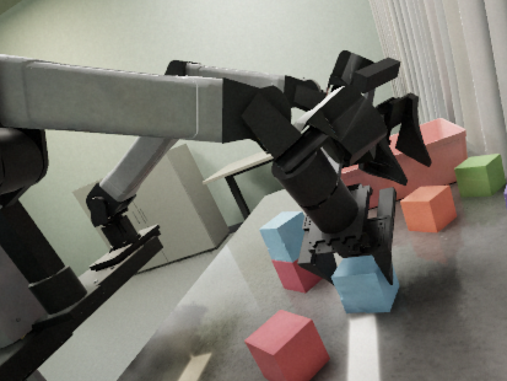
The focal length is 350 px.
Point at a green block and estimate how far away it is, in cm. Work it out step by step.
Pixel: (481, 168)
Opposite edges: (476, 156), (483, 196)
Apparent size = sqrt((483 - 476)**2 + (196 - 156)**2) = 41 px
Actual size ~ 8.1 cm
Distance = focal length * actual size / apparent size = 350 * 8.1 / 41 = 69.1 cm
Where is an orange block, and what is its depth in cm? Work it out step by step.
Pixel: (424, 213)
Opposite edges: (403, 215), (453, 203)
Apparent size = sqrt((453 - 403)**2 + (215 - 203)**2) = 51 px
Actual size ~ 8.5 cm
Distance = focal length * actual size / apparent size = 350 * 8.5 / 51 = 58.3 cm
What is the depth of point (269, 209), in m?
1.190
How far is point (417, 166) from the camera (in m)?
0.758
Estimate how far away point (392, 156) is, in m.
0.577
